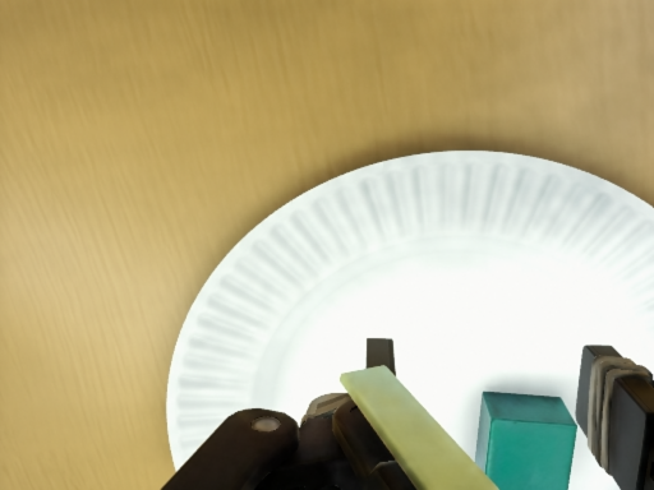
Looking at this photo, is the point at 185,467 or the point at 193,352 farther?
the point at 193,352

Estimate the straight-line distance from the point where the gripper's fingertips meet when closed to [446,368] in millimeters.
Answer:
91

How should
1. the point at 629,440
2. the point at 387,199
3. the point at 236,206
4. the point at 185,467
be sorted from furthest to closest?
1. the point at 236,206
2. the point at 387,199
3. the point at 629,440
4. the point at 185,467

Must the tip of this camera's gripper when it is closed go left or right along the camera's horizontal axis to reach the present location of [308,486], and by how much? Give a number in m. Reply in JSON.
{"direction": "left", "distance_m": 0.044}

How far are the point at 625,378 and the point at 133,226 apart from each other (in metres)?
0.190

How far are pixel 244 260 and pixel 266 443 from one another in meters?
0.131

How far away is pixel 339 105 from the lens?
0.792 ft

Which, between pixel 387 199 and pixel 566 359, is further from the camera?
pixel 566 359

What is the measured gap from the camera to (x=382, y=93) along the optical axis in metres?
0.239

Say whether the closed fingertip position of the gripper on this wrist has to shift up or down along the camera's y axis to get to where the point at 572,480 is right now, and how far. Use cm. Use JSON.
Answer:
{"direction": "down", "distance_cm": 6.4}

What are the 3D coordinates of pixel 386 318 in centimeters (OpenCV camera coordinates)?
(2.4, 2.9, 25.7)

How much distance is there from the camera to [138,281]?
0.870ft

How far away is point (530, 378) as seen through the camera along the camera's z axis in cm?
25.7

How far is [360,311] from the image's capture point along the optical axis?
0.844ft

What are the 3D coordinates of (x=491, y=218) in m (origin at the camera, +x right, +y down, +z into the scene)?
(0.060, -0.010, 0.233)

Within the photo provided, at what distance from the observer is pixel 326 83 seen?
0.240 meters

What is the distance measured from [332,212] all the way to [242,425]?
0.124 metres

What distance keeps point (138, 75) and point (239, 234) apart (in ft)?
0.236

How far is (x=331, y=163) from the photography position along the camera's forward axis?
0.247m

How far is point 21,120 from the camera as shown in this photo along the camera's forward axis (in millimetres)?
254

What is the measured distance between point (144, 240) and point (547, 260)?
0.158 m

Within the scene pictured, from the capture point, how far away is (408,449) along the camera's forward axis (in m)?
0.096

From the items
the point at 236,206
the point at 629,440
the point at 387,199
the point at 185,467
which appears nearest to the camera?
the point at 185,467

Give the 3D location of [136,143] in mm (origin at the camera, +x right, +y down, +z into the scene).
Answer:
(-75, -40, 252)

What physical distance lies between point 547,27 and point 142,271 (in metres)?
0.181

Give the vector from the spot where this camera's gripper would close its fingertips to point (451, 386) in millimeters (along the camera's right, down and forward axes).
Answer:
(10, 23, 91)

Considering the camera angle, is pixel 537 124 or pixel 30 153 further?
pixel 30 153
